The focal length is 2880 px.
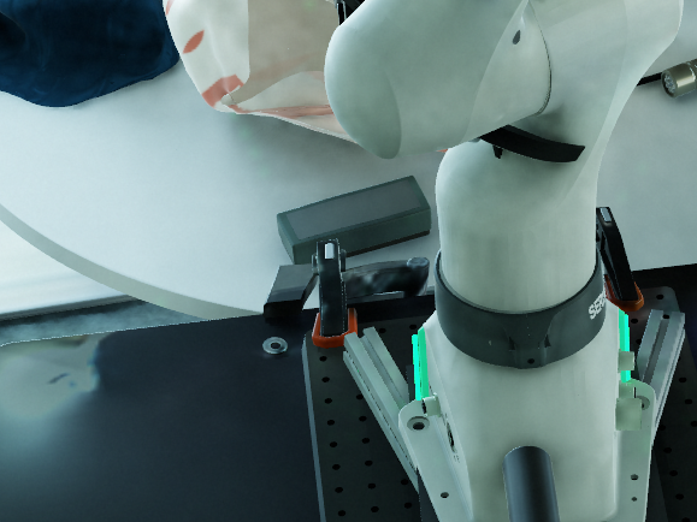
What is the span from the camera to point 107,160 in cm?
257.3

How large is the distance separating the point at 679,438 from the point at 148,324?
1519mm

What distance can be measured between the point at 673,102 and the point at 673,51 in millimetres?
80

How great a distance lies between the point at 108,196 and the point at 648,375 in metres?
0.592

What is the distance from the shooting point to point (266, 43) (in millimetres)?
2609

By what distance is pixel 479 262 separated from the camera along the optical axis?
196.9 cm

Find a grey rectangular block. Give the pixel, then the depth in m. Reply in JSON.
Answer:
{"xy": [368, 224], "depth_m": 2.421}

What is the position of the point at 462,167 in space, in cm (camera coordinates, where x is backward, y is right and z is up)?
(-196.5, 7.8, 6.4)

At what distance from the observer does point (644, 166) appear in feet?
8.204

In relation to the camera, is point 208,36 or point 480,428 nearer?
point 480,428

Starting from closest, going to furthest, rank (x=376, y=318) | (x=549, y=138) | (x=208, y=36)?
1. (x=549, y=138)
2. (x=376, y=318)
3. (x=208, y=36)

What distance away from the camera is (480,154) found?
1963 millimetres

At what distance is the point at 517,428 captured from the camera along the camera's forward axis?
6.522ft

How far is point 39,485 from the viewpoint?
2.160 metres

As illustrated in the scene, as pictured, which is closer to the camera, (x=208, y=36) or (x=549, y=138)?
(x=549, y=138)

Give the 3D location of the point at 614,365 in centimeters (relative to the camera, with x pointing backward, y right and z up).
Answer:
(-203.1, 18.7, -7.3)

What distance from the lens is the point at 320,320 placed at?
2.249 meters

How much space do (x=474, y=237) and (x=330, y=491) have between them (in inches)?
10.24
